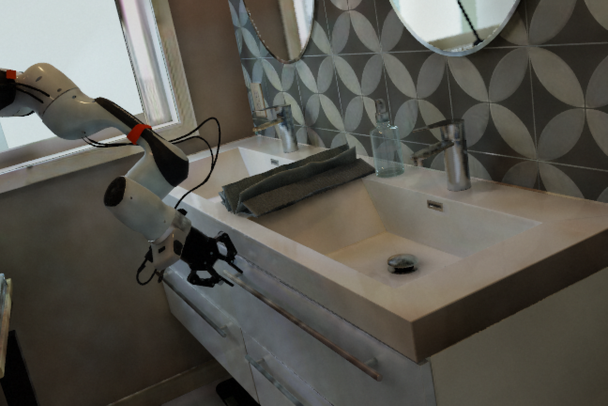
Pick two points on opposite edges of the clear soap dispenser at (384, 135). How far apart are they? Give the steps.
Physical span ≈ 19.3 cm
Edge pixels: (379, 98), (390, 177)
Span in pixels = sqrt((390 - 379)^2 + (177 - 98)^2) = 80 px
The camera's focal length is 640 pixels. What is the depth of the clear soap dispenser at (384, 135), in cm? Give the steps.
Distance from the camera = focal length * physical span / span in pixels = 640 * 19.3 / 80 = 154.4 cm
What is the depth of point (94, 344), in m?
2.290
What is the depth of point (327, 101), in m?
1.884
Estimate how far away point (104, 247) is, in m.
2.241
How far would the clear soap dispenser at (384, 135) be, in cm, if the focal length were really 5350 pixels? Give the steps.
Distance from the camera = focal length * physical span / span in pixels = 5350 * 19.3 / 80 = 1290.7 cm
